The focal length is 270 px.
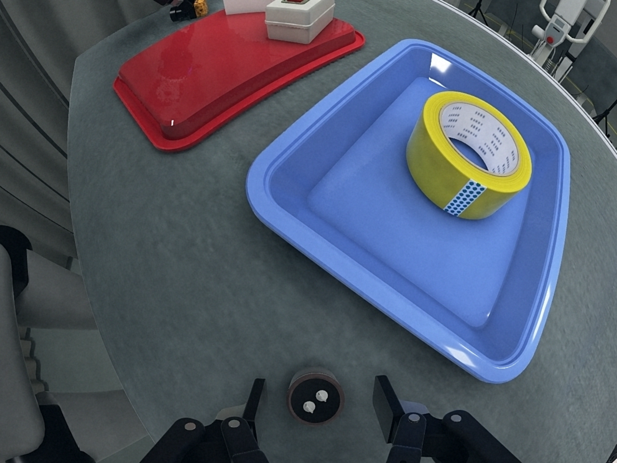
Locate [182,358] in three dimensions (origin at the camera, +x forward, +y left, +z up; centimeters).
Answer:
(16.8, 9.4, -9.4)

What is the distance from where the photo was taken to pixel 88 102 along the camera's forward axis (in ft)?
0.94

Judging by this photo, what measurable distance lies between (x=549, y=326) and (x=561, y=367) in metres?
0.05

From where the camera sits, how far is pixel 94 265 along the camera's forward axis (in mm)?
193

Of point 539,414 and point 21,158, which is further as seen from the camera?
point 21,158

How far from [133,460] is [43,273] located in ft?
3.34

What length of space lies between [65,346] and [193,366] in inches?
51.46

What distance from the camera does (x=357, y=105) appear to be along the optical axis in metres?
0.23

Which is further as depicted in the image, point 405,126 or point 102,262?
point 405,126

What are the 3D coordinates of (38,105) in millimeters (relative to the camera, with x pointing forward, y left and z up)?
(387, 720, 335)

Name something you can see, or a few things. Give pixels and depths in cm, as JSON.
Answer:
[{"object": "yellow tape", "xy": [466, 113], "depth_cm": 20.2}, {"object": "red tray", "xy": [228, 47], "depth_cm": 26.6}, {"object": "hoist", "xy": [537, 34], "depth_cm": 84.5}]

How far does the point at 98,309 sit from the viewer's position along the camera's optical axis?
17.8cm

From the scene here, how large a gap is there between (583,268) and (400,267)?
9.95 inches

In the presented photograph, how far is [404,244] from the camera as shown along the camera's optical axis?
7.79 inches

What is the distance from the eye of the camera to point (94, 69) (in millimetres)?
326

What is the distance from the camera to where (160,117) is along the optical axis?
0.728ft

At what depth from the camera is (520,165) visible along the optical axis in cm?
16.7
